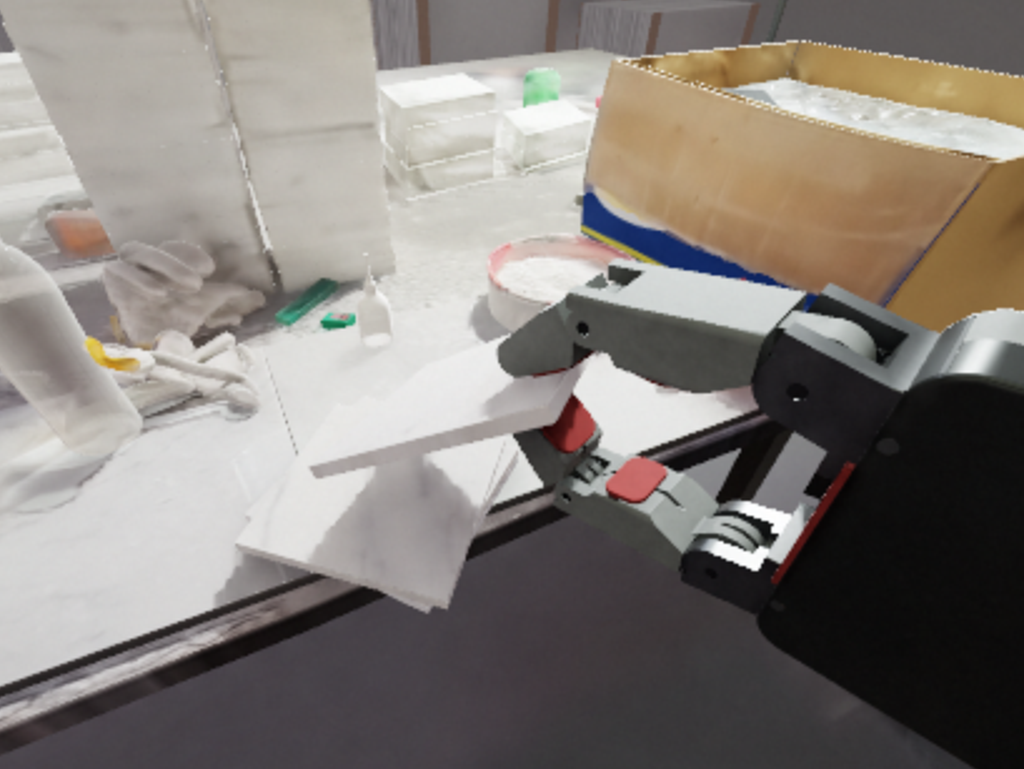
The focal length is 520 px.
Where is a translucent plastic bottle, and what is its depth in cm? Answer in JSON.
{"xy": [66, 379], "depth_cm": 39.3}
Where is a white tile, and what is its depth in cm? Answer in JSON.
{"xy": [474, 387], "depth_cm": 28.4}
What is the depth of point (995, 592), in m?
0.149
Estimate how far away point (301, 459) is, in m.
0.399
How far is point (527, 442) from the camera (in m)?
0.275
